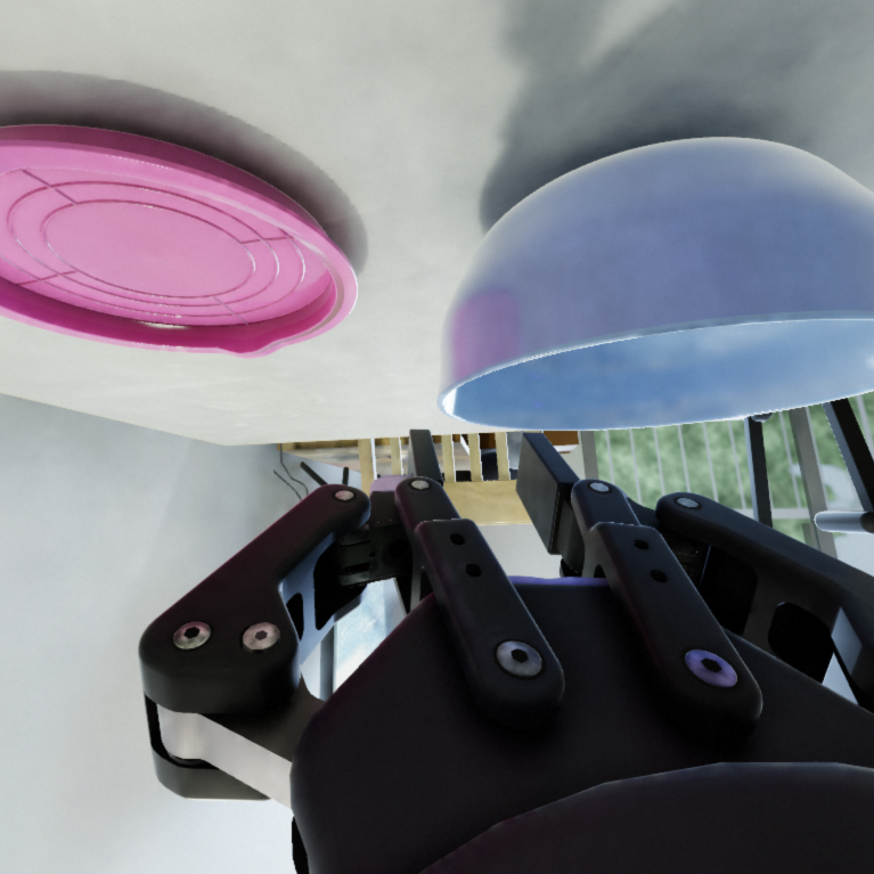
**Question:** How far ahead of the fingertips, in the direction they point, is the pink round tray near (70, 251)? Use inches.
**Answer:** The gripper's remaining advance to be level with the pink round tray near (70, 251) is 3 in.

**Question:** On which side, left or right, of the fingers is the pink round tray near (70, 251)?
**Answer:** With the gripper as reference, the pink round tray near (70, 251) sits to the left.

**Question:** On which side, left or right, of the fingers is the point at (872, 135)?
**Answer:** Measured against the claw, the point at (872, 135) lies right.

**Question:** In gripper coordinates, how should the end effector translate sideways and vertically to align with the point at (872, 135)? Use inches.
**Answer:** The alignment correction needed for the point at (872, 135) in the gripper's own frame is 5 in to the right and 4 in up.

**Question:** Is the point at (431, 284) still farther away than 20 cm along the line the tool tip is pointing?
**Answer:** no

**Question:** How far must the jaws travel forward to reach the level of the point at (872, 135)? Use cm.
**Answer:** Moving straight along its axis, the tool tip reaches the level of the point at (872, 135) after 2 cm.

